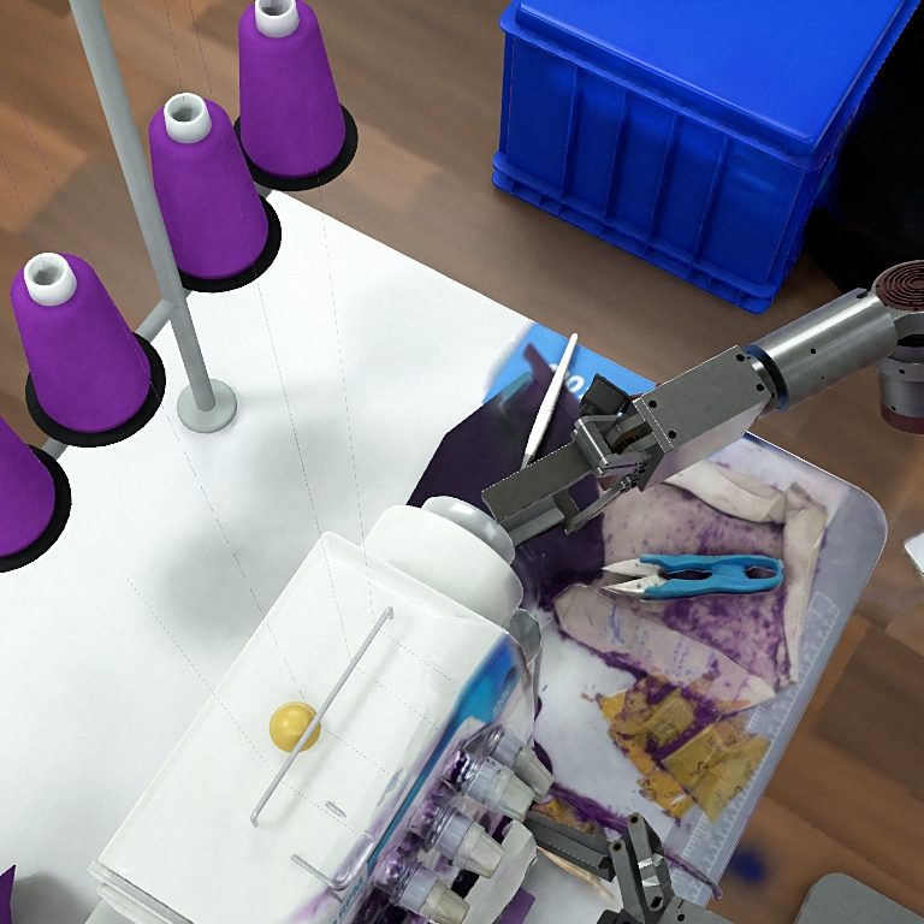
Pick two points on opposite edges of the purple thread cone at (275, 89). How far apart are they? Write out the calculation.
Actual size ≈ 6.1 cm
Edges: (239, 90), (335, 88)
Apparent size = √((335 - 239)² + (90 - 88)²) = 96 px
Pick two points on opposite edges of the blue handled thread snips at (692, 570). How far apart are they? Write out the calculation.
Actual size ≈ 3.0 cm
Edges: (692, 554), (692, 597)
Apparent size = 597 - 554 = 43 px
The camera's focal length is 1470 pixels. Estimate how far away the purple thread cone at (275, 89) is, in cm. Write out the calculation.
Depth = focal length · actual size / apparent size = 1470 · 6.1 / 96 = 93.4 cm
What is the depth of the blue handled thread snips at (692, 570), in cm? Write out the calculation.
Depth = focal length · actual size / apparent size = 1470 · 3.0 / 43 = 102.6 cm
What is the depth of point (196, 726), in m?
0.75
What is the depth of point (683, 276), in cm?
200.3
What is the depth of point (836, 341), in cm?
95.7
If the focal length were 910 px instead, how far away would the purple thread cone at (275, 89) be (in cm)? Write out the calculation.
Depth = focal length · actual size / apparent size = 910 · 6.1 / 96 = 57.8 cm
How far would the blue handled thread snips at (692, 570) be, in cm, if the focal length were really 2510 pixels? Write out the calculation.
Depth = focal length · actual size / apparent size = 2510 · 3.0 / 43 = 175.1 cm
